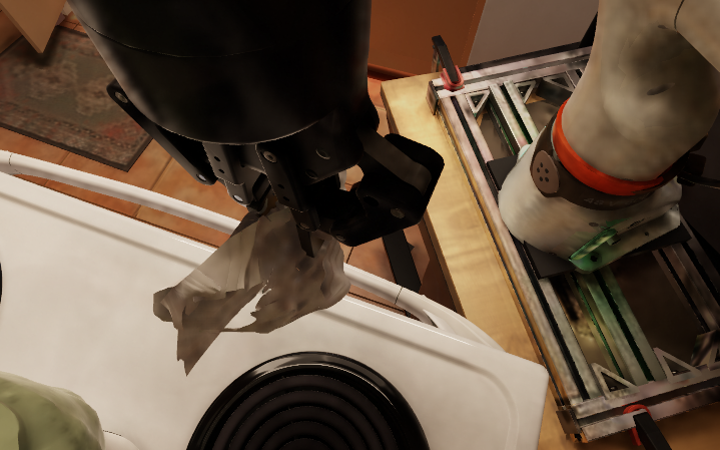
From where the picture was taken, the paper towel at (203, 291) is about 0.20 meters away.
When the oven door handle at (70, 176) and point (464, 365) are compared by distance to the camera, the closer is point (464, 365).
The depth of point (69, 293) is 0.39 meters.
